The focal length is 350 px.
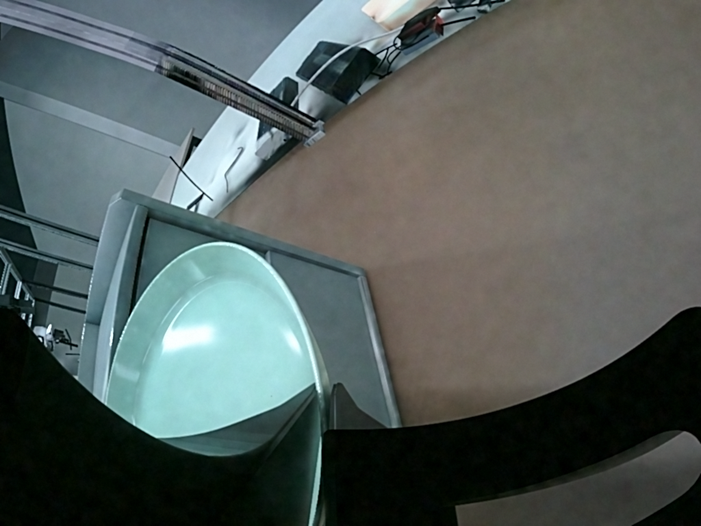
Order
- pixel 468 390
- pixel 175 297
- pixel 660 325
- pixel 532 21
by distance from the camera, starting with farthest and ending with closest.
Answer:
pixel 532 21 → pixel 468 390 → pixel 660 325 → pixel 175 297

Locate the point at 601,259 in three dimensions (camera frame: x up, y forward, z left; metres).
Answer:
(0.003, 0.277, -0.241)

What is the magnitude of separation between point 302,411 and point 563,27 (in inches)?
21.32

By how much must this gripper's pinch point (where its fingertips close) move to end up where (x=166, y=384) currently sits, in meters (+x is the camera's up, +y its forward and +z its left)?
(-0.028, 0.065, 0.102)

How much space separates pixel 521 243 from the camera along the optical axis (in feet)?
1.144

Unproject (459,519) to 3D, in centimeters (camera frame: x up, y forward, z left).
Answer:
(-28.4, 30.3, -12.0)

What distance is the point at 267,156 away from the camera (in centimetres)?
92.3

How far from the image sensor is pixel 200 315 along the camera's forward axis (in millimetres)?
181

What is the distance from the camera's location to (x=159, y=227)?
13.00 inches

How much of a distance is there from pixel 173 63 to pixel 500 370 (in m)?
0.696

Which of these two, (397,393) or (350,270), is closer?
(397,393)

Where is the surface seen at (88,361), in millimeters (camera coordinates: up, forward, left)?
(-163, 449, 432)

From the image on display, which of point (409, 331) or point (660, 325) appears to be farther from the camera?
point (409, 331)

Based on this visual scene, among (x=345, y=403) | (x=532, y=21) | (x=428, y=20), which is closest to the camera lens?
(x=345, y=403)

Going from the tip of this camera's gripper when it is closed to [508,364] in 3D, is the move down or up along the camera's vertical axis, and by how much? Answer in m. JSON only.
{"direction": "down", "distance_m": 0.059}

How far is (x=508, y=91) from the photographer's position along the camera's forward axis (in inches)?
15.73

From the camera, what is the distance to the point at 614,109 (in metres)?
0.284

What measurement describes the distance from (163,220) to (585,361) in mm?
448

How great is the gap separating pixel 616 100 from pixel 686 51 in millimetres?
124

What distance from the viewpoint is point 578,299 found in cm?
28.7

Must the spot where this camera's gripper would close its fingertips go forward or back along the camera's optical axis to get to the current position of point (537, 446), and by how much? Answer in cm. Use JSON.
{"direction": "back", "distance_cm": 9.2}

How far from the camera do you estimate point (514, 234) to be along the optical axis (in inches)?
14.06

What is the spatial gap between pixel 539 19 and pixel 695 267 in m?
0.400

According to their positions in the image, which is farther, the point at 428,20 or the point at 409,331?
the point at 428,20

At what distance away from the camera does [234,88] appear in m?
0.599

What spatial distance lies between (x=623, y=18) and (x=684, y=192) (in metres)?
0.255

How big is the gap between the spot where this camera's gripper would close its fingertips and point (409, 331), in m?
0.331
